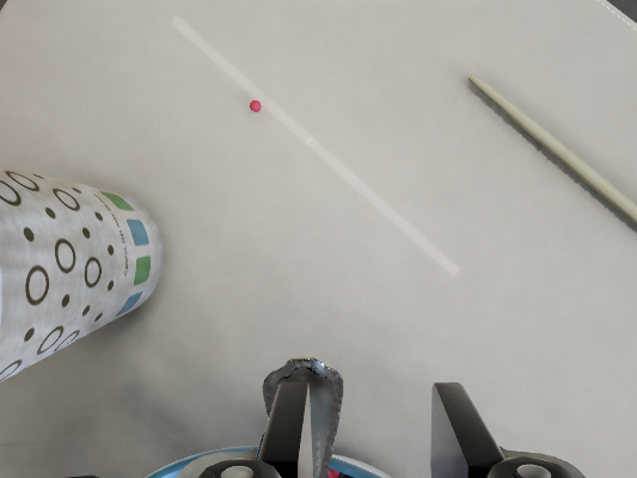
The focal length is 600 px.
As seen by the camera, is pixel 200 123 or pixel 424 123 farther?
pixel 200 123

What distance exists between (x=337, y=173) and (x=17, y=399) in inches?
7.60

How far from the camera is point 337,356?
25.4 cm

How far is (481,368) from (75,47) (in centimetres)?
22.9

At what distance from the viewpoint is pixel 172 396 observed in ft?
0.902

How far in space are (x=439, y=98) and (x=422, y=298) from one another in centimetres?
8.1

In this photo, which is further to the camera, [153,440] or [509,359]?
[153,440]

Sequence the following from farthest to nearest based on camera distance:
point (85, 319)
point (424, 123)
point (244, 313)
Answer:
point (244, 313)
point (424, 123)
point (85, 319)

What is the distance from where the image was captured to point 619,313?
224 millimetres

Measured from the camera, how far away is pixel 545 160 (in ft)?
0.750

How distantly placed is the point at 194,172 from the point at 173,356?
84mm

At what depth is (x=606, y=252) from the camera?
225 millimetres

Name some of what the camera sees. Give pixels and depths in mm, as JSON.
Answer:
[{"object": "thin beige rod", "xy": [613, 192], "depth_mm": 218}]

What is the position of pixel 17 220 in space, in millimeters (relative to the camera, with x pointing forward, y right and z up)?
(178, -88, 5)

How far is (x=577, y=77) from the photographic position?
22.4cm

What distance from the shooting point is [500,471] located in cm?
8.0

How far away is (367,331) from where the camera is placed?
0.820ft

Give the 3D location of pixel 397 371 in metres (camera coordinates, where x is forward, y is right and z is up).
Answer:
(0.248, 0.033, -0.055)
